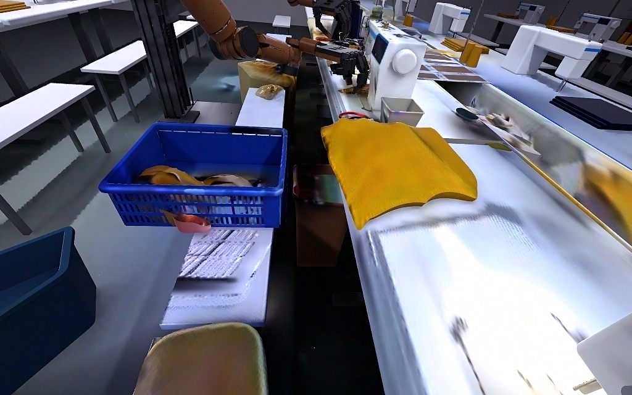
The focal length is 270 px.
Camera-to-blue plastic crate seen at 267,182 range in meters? Around 1.128 meters.
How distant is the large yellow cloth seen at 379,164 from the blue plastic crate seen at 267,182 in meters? Around 0.572 meters.
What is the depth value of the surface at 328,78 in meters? Around 1.291 meters.
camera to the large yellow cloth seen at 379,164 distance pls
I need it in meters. Around 0.687 meters.
